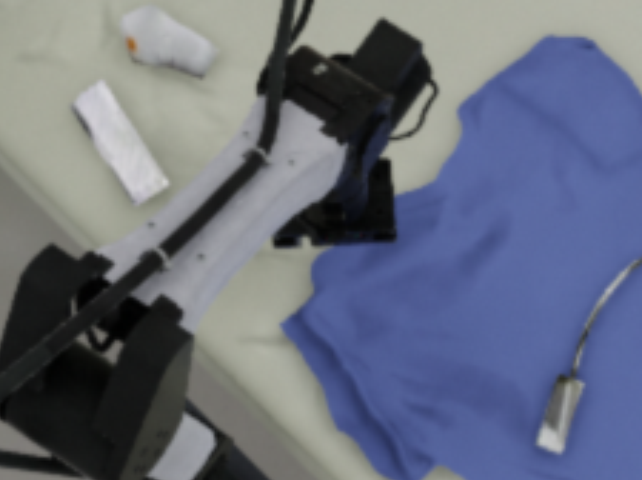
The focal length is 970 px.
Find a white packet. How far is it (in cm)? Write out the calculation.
Pixel: (144, 30)
Edge pixels: (121, 20), (206, 71)
Apparent size = sqrt((206 - 121)**2 + (71 - 20)**2) = 99 px
True size ~ 10.0 cm
Depth = focal length * true size / apparent size = 970 * 10.0 / 99 = 98.0 cm
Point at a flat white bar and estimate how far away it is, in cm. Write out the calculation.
Pixel: (101, 118)
Edge pixels: (85, 91), (151, 194)
Apparent size = sqrt((151 - 85)**2 + (194 - 91)**2) = 122 px
True size ~ 12.8 cm
Depth = focal length * true size / apparent size = 970 * 12.8 / 122 = 101.8 cm
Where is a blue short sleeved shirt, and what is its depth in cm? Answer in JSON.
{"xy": [472, 381], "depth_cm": 96.3}
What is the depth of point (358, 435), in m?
0.939
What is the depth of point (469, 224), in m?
0.985
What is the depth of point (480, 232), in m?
0.981
